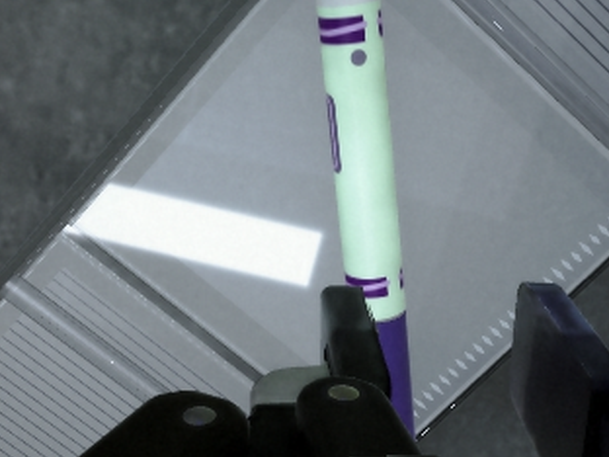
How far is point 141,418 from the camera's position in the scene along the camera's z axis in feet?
0.385

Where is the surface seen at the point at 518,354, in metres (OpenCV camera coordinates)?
(0.037, 0.022, 0.171)

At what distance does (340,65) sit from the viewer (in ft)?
0.751

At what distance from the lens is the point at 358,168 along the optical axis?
237mm

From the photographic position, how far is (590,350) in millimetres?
145

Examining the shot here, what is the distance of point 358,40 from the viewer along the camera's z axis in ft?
0.742

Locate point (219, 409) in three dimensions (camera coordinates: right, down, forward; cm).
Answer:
(-1.0, 2.2, 12.0)

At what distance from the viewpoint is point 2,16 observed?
24.1 cm

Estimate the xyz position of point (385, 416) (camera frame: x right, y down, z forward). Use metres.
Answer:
(0.010, 0.023, 0.120)

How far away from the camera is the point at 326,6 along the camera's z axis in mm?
225

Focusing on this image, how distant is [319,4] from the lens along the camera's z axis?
0.228 meters

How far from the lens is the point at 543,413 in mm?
156

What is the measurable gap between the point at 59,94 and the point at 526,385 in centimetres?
14.2
